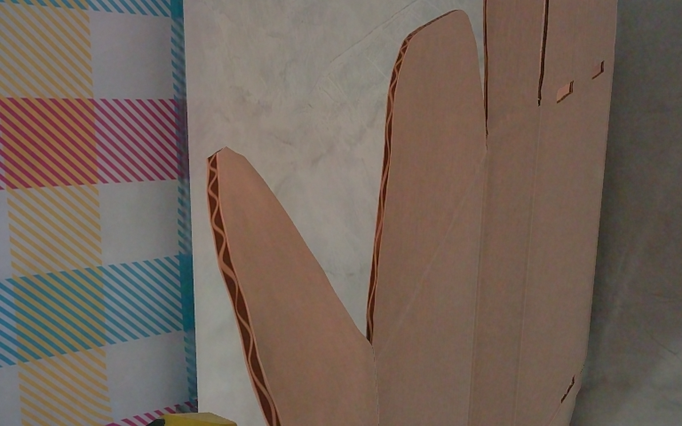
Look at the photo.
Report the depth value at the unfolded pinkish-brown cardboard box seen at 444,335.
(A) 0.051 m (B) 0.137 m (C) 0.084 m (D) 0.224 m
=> B
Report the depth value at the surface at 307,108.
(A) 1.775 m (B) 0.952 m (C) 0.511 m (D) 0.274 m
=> C
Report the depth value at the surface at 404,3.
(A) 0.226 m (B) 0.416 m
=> B
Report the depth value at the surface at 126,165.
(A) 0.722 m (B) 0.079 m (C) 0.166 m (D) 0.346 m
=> A
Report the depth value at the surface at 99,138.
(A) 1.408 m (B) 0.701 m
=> B
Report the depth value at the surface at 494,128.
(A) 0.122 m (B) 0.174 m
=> B
